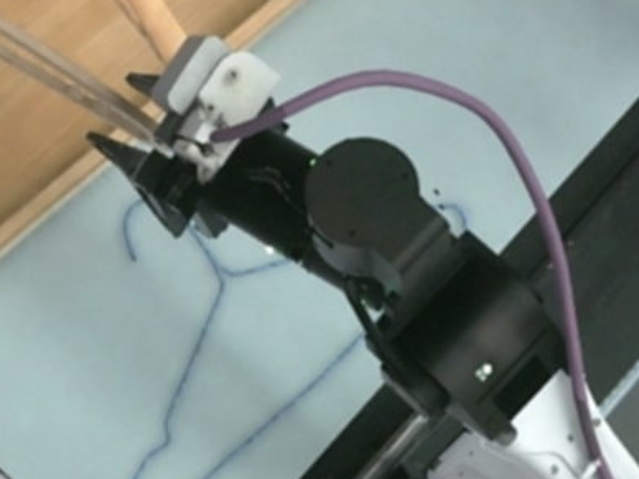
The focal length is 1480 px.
Measured from the camera, the wide wooden hanger seen at <145, 12> is 867 mm away.
distance from the wide wooden hanger seen at <145, 12> to pixel <208, 181> is roughly 143 mm
From the lens, pixel <601, 305> is about 1371 mm away.
The segment joining pixel <363, 432> and pixel <381, 415> has a length of 22 mm.
From the lens, pixel <45, 13> is about 1316 mm away.
In camera coordinates, pixel <381, 415> has a depth of 1350 mm.
From the camera's viewpoint, the closer of pixel <392, 170> and pixel <363, 432> is pixel <392, 170>.
